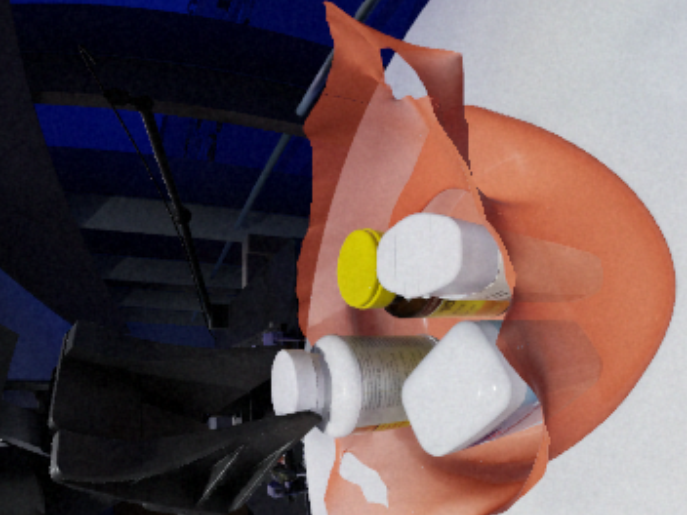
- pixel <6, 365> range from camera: 0.138 metres.
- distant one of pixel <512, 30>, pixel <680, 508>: Pixel <512, 30>.
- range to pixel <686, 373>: 0.122 metres.
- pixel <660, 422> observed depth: 0.129 metres.
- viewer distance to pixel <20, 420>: 0.138 metres.
